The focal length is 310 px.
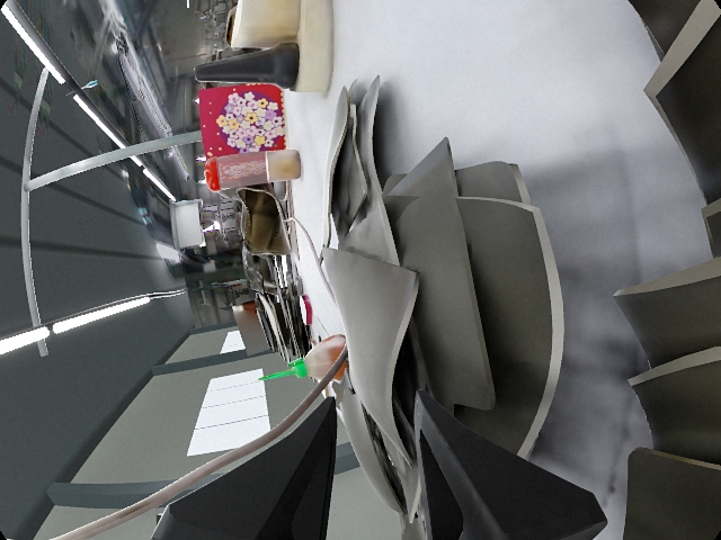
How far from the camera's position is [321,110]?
1.244ft

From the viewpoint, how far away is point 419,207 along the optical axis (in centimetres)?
14.5

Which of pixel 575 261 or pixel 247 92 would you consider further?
pixel 247 92

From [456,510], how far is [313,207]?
1.628 feet

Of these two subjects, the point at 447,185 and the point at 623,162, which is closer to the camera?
the point at 623,162

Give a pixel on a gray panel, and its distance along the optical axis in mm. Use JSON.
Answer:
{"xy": [510, 177], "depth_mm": 79}

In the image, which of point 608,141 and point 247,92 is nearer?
point 608,141

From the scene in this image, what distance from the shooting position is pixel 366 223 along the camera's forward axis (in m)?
0.195

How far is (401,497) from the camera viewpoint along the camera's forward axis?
22.4 cm

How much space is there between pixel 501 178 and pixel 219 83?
1.333 meters

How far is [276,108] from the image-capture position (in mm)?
645

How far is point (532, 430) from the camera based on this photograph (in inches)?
3.63

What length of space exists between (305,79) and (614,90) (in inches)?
12.88

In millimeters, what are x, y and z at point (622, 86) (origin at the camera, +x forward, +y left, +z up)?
(64, -90, 63)

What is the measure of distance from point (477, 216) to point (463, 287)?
0.027m

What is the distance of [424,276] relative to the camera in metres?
0.139

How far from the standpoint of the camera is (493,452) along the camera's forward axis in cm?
5.2

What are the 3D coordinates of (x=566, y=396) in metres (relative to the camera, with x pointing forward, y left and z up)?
(0.113, -0.097, -0.060)

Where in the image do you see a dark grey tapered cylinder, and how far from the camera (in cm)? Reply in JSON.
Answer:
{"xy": [276, 60], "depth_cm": 30.1}
